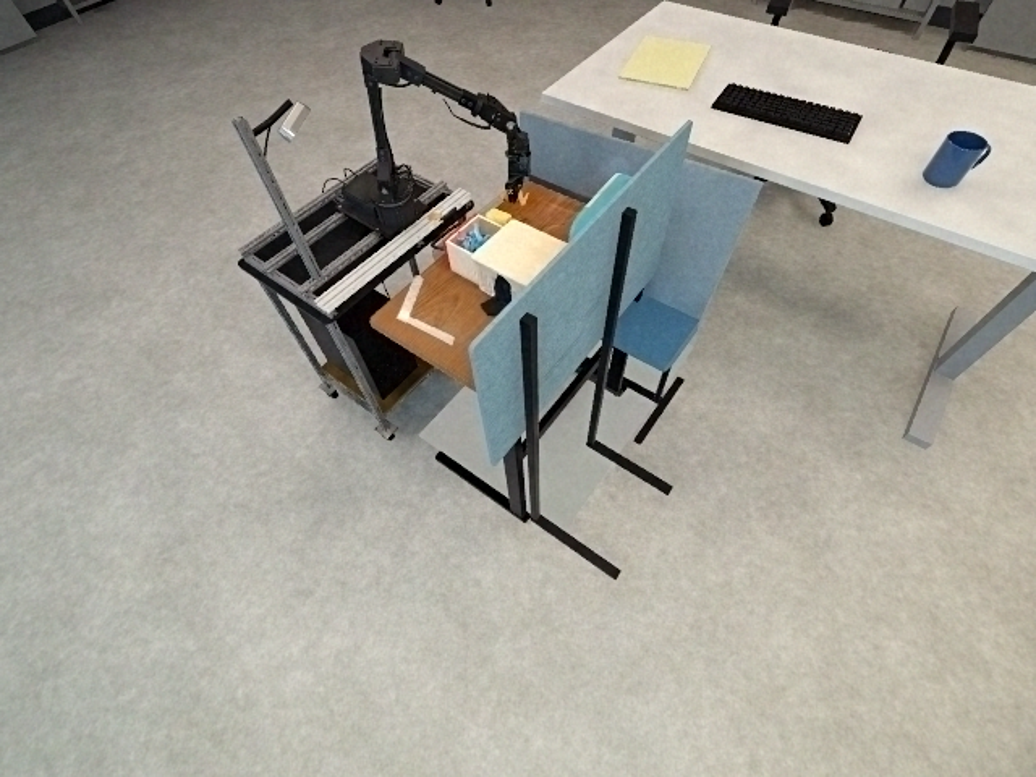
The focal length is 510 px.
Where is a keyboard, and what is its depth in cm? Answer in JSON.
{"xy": [743, 104], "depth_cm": 137.2}
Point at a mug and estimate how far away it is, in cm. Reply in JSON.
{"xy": [954, 164], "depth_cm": 112.8}
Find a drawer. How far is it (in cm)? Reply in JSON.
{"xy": [468, 267], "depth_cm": 112.6}
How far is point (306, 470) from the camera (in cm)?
164.3
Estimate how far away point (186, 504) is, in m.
1.595
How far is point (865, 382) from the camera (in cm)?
174.0
